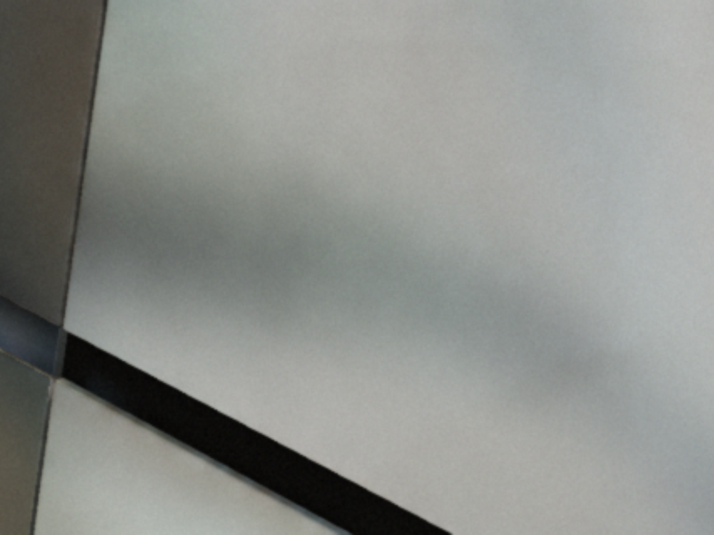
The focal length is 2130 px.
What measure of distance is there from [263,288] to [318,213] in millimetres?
33

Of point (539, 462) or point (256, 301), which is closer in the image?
point (539, 462)

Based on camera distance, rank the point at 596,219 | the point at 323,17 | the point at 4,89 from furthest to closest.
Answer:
1. the point at 4,89
2. the point at 323,17
3. the point at 596,219

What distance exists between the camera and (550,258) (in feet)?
1.833

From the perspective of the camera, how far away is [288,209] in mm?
607

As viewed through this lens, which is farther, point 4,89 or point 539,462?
point 4,89

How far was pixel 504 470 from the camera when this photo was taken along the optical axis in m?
0.584

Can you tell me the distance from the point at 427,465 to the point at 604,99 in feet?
0.404

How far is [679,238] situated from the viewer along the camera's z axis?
535 mm

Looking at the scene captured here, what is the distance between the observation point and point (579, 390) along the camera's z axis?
563 mm

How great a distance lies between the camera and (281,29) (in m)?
0.594

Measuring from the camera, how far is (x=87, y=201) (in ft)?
2.145

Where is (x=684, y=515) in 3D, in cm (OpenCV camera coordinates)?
(8.5, 6.4, 55.3)

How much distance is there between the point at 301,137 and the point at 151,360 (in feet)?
0.319

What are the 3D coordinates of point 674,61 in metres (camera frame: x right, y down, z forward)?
(0.078, -0.051, 0.524)

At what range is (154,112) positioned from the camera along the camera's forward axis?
629 millimetres

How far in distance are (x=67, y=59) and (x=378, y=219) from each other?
0.120 m

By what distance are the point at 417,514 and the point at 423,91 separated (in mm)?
122

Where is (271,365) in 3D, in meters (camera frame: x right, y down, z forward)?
(-0.025, 0.029, 0.625)

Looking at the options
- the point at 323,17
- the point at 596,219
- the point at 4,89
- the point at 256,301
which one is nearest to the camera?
the point at 596,219

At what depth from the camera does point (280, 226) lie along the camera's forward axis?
2.004 ft

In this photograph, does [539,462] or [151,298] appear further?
[151,298]

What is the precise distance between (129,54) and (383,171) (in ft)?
0.310
